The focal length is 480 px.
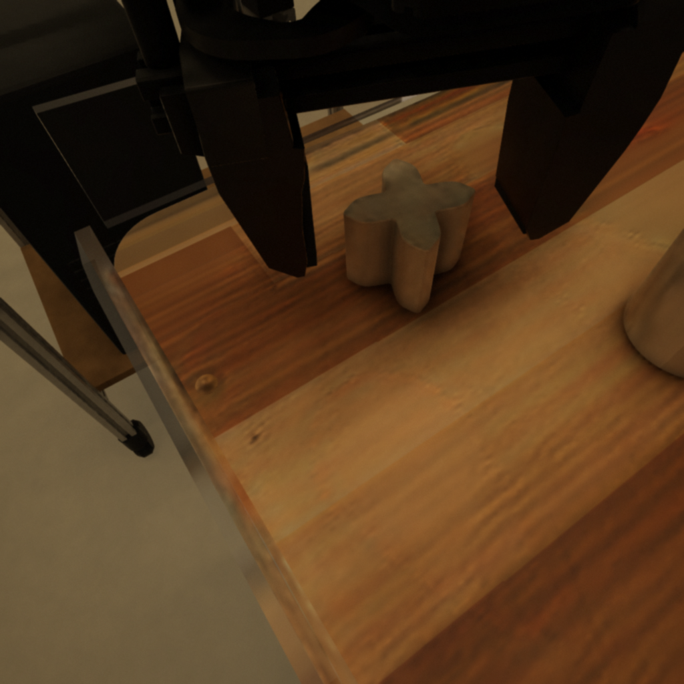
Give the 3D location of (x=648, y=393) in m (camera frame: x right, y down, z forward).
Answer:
(0.073, 0.012, 0.115)

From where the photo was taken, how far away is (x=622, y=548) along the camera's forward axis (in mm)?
97

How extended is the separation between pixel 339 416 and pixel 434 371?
0.026 metres

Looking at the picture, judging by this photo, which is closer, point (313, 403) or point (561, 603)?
point (561, 603)

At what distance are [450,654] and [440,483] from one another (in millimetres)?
31

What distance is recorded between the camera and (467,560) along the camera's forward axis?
3.82 inches

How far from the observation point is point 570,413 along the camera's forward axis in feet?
0.370

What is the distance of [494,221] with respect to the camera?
147 mm

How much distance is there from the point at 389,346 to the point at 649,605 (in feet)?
0.246

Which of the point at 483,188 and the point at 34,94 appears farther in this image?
the point at 34,94

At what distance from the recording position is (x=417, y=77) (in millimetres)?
86

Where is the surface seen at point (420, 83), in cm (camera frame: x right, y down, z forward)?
(1.4, -4.7, 8.7)

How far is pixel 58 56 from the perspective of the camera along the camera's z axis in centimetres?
34.4

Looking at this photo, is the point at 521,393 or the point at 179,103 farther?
the point at 521,393

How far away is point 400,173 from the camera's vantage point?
0.406ft

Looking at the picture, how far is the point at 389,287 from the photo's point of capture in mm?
135
